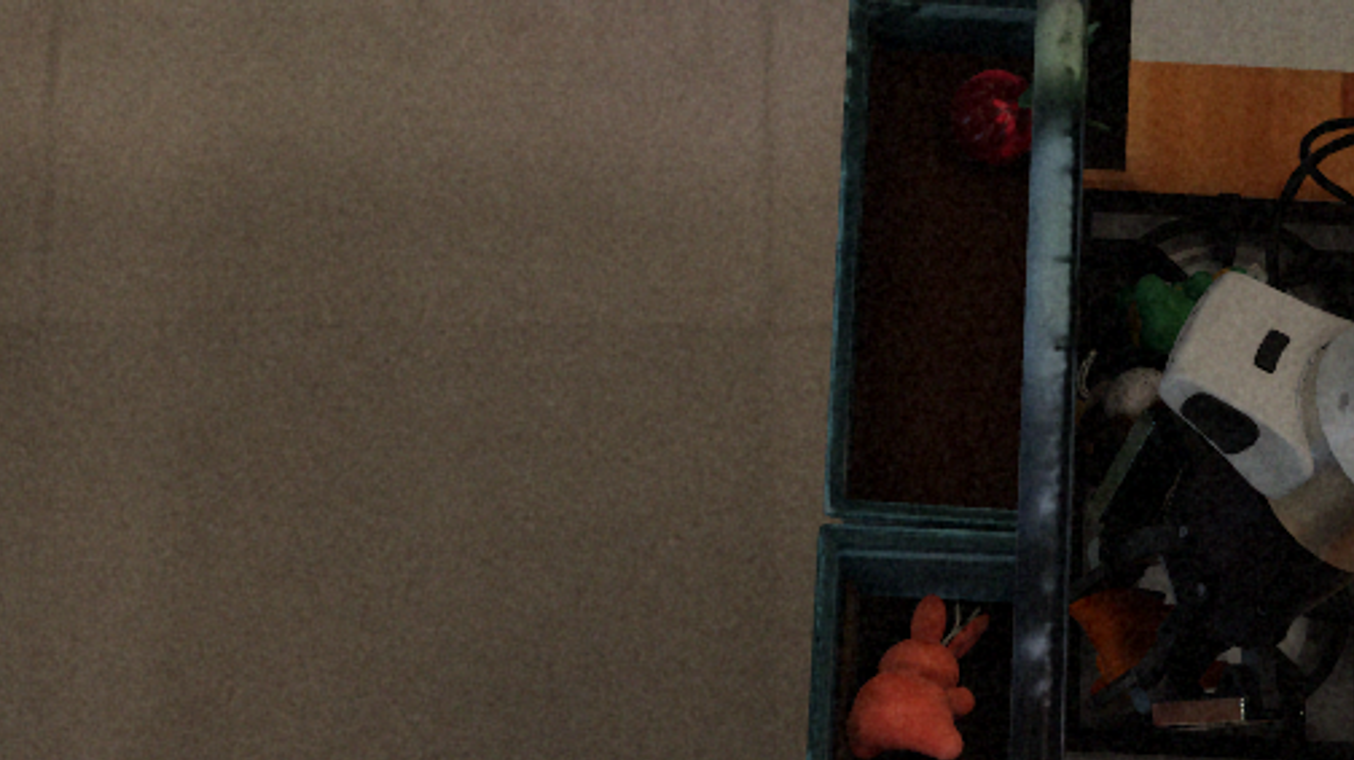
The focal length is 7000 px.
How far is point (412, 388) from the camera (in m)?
3.829
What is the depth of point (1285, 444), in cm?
270.6
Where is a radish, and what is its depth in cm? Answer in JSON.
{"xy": [981, 135], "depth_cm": 306.1}
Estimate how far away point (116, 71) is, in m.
3.908
